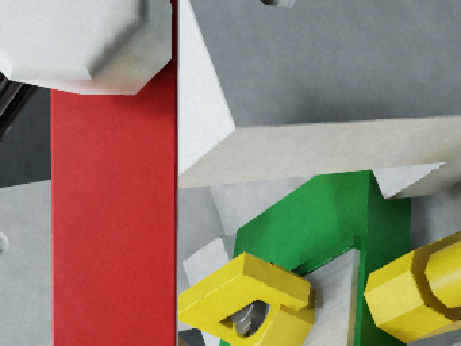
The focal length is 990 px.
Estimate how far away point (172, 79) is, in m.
0.12
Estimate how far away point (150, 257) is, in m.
0.13
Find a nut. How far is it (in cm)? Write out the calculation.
Location: (196, 304)
Endpoints: (205, 278), (306, 336)
Size in the image = sqrt((306 - 205)^2 + (336 - 278)^2) = 116 px
Real size ≈ 3.2 cm
Depth = focal length * real size / size in the image = 990 * 3.2 / 116 = 27.3 cm
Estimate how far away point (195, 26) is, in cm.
19.1
